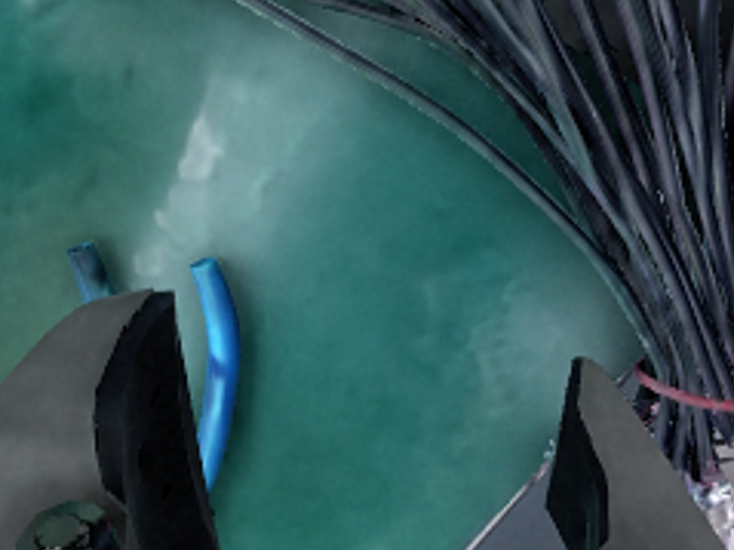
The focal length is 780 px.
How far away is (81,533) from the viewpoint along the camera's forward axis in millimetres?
77

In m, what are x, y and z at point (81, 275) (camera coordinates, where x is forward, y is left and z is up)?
(0.245, 0.090, 0.000)

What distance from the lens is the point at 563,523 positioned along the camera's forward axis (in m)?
0.115

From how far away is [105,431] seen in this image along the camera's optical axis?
8.5 cm

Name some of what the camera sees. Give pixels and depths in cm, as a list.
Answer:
- blue handled pliers [222, 361]: 25.3 cm

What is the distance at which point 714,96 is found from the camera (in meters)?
0.188

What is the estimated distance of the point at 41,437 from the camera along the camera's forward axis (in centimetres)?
8.4

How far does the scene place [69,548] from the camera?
2.98 inches

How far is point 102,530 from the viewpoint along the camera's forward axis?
79mm

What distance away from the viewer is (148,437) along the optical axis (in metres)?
0.102

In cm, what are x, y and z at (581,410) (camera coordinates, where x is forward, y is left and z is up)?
(10.8, -3.0, -1.9)
